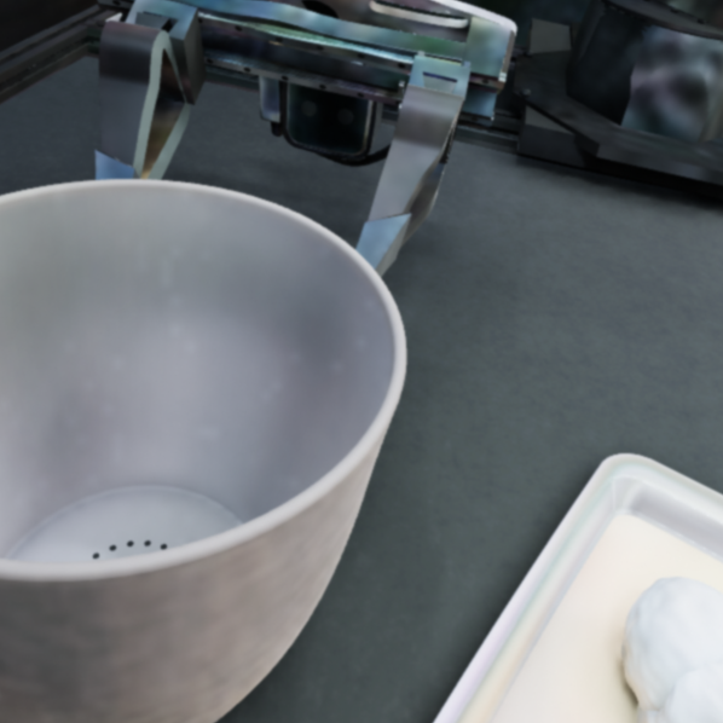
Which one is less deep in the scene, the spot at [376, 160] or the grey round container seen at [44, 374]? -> The grey round container seen at [44, 374].
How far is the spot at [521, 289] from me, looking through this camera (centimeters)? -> 40.0 cm.
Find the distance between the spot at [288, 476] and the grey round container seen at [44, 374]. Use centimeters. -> 7.9 cm.
